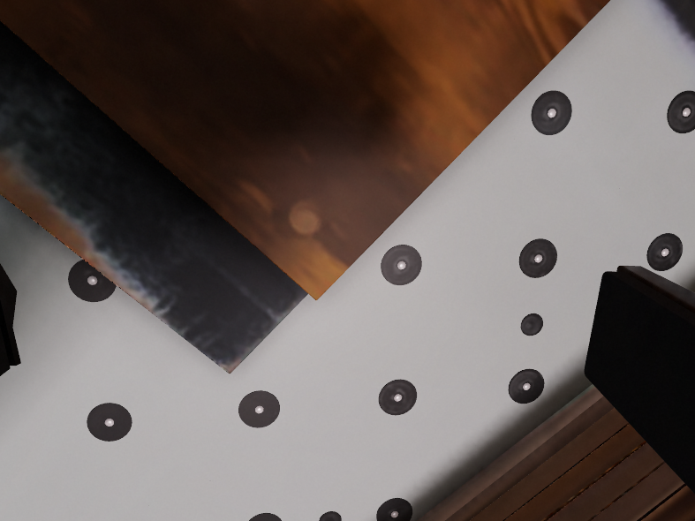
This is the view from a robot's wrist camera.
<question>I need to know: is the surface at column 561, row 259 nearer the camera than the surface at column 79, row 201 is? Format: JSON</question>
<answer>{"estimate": false}</answer>
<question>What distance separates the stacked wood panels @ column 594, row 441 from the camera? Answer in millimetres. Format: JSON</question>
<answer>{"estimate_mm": 257}</answer>
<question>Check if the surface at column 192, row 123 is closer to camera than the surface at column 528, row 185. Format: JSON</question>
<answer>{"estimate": true}</answer>
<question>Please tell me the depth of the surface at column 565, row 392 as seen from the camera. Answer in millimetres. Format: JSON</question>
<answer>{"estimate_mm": 289}</answer>
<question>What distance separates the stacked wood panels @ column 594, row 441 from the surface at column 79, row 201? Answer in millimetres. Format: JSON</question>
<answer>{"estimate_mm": 259}</answer>
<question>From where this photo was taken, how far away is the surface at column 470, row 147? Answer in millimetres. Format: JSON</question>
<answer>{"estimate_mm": 242}</answer>
